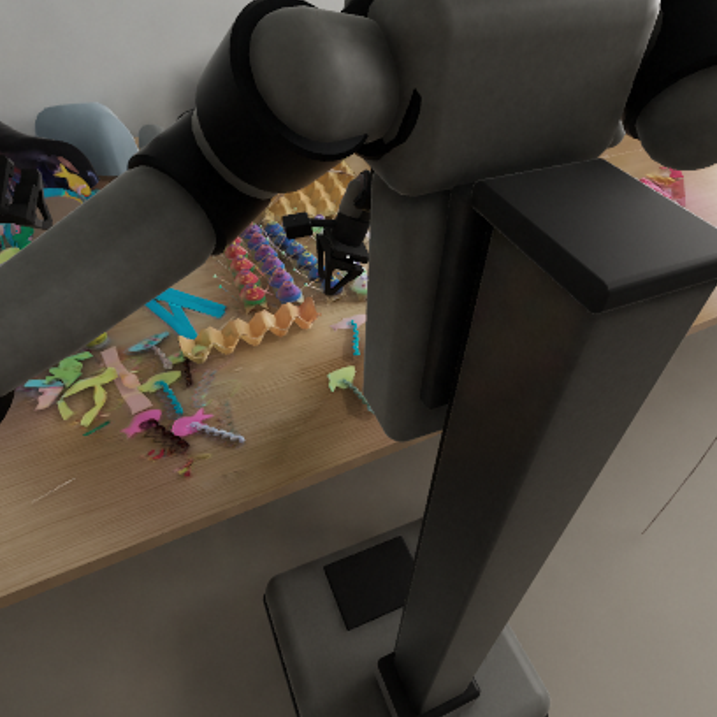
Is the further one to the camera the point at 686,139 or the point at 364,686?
the point at 364,686

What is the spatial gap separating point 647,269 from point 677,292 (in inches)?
1.57

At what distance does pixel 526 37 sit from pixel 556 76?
0.04 metres

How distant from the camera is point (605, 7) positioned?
32.6 cm

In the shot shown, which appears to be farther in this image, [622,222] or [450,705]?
[450,705]

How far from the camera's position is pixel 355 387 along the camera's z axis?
86.2cm

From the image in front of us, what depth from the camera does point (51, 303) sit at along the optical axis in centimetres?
31.8

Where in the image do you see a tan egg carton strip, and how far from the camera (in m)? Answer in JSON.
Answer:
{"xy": [255, 329], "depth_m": 0.943}

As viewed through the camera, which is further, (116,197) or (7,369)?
(116,197)

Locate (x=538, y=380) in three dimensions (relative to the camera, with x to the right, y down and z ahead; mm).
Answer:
(116, 14, 341)

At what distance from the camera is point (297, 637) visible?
1.10 metres

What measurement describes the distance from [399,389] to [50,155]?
114.4 centimetres

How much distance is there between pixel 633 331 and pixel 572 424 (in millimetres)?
83

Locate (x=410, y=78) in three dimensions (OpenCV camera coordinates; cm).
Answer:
(3.1, -16.5, 31.5)

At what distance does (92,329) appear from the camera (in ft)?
1.12

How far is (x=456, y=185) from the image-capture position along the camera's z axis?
362 millimetres

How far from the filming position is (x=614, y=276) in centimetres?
27.2

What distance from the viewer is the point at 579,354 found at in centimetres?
30.5
